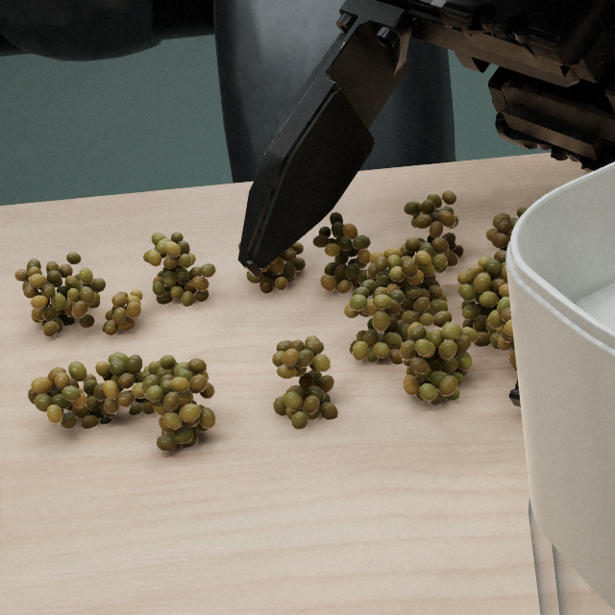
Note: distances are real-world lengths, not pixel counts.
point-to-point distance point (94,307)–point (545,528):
25cm
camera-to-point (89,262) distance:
46cm
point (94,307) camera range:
41cm
